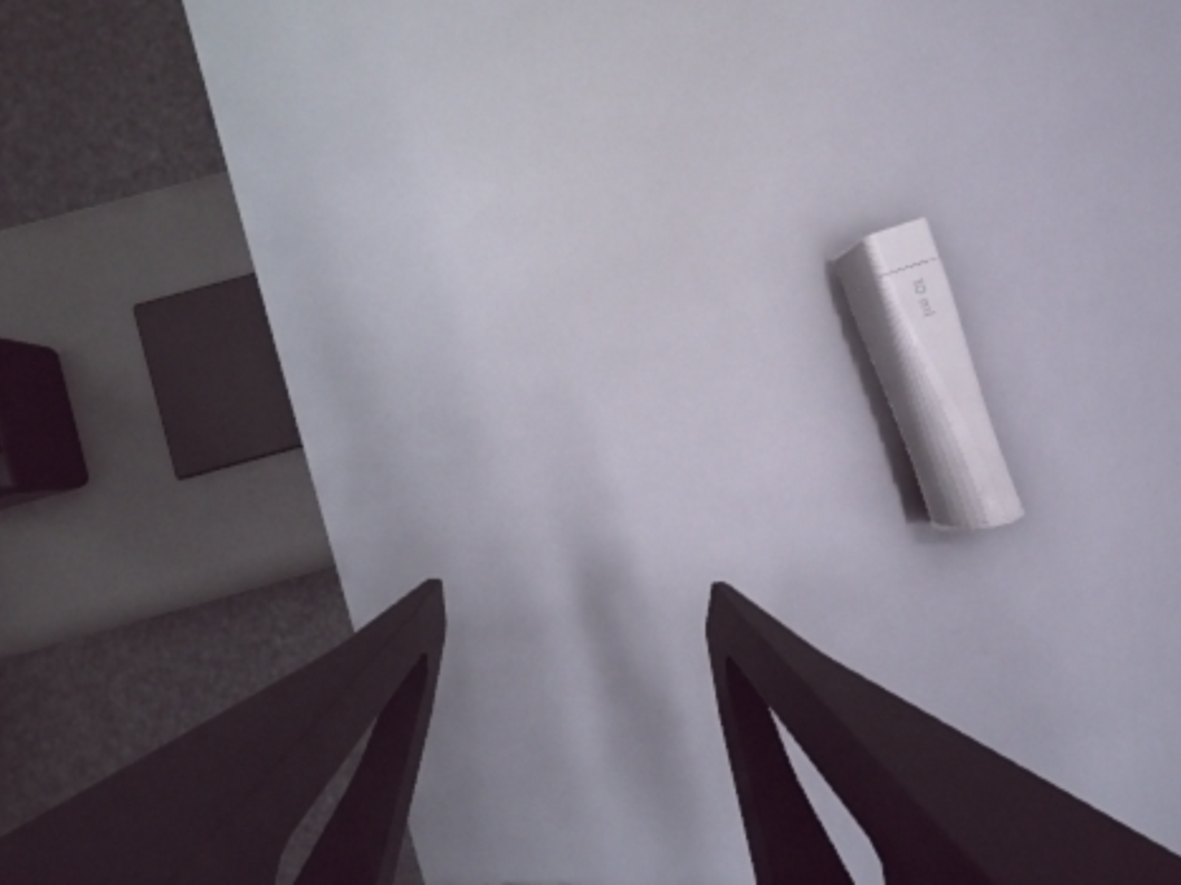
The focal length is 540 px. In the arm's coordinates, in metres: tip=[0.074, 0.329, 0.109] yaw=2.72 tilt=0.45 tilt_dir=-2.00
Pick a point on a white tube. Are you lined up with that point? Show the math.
White tube: at (942, 375)
Where the gripper would land: (573, 555)
Gap right in the picture ≈ 0.100 m
Gap up in the picture ≈ 0.055 m
Picture right, in the arm's axes = (cos(yaw), sin(yaw)) = (cos(2.72), sin(2.72)) = (-0.912, 0.409)
Picture up, in the arm's axes = (-sin(yaw), cos(yaw)) = (-0.409, -0.912)
Move = gap right × picture right + gap up × picture up = 0.100 × (-0.912, 0.409) + 0.055 × (-0.409, -0.912) = (-0.114, -0.009) m
Goal = tip + move = (0.074, 0.329) + (-0.114, -0.009) = (-0.040, 0.320) m
Length of the move = √((-0.114)² + (-0.009)²) = 0.114 m
Lined up (within 0.02 m)? 0.114 ≥ 0.02, so no
